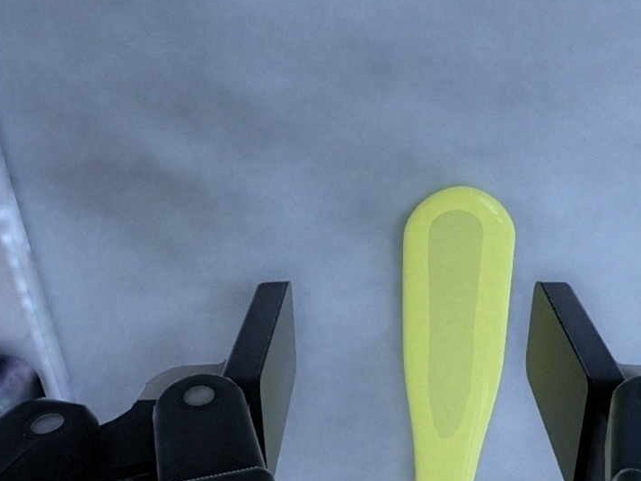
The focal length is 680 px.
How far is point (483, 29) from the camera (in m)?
0.124
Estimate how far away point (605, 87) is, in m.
0.128
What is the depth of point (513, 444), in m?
0.170
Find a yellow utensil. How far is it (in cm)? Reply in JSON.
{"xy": [443, 241], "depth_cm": 13.7}
